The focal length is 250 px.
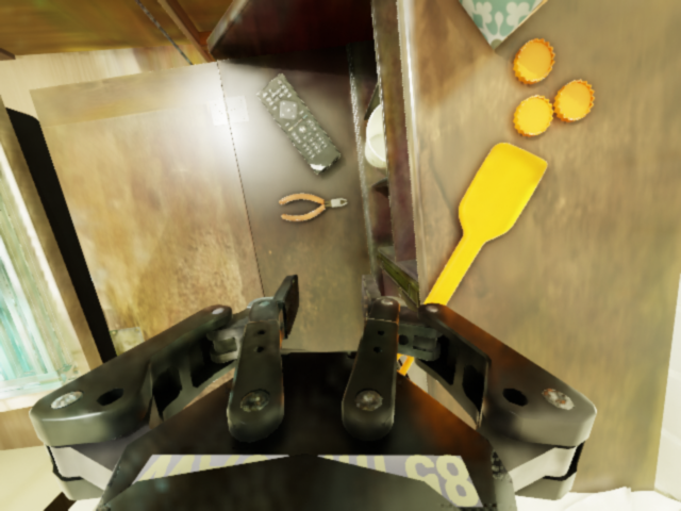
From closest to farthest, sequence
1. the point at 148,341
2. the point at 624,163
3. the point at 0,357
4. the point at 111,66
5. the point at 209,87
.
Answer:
the point at 148,341 → the point at 624,163 → the point at 209,87 → the point at 0,357 → the point at 111,66

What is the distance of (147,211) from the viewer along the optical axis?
1.534ft

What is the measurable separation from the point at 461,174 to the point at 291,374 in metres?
0.227

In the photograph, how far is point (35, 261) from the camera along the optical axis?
0.474 m

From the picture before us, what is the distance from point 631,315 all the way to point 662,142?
0.173 m

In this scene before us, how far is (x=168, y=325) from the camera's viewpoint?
20.10 inches

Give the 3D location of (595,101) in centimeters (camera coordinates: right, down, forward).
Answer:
(22.8, -13.8, 22.2)

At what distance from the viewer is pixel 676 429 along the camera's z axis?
0.298 metres

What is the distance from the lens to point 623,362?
0.894ft

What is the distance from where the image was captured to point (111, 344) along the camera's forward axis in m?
0.590

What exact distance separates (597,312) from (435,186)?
0.222 meters

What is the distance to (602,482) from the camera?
0.989 feet

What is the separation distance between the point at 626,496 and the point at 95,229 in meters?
0.897

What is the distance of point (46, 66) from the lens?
3.546 ft

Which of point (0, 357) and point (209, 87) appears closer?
point (209, 87)

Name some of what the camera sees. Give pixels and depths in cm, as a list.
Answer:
- remote control (293, 115): 41.9 cm
- small round disc (566, 109): 21.7 cm
- spatula (503, 195): 22.1 cm

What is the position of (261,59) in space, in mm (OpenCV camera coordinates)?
(-136, -337, 426)

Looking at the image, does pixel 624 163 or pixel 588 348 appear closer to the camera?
pixel 624 163
